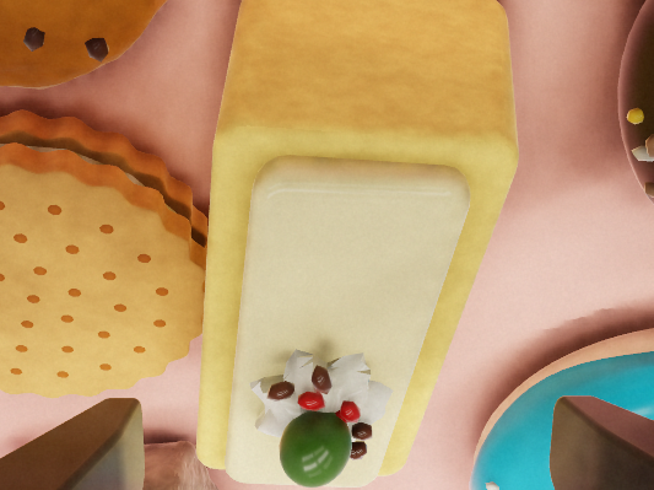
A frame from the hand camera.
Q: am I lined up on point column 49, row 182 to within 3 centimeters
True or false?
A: false
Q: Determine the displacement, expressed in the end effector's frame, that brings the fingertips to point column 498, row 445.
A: right: 3.0 centimeters / down: 2.2 centimeters / forward: 4.0 centimeters
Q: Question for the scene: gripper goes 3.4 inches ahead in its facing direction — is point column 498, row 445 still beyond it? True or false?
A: false
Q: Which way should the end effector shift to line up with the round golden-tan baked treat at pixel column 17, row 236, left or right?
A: left
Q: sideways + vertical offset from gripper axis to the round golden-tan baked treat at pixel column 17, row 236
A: left: 4.3 centimeters / up: 2.1 centimeters
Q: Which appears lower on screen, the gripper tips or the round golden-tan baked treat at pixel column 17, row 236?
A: the gripper tips
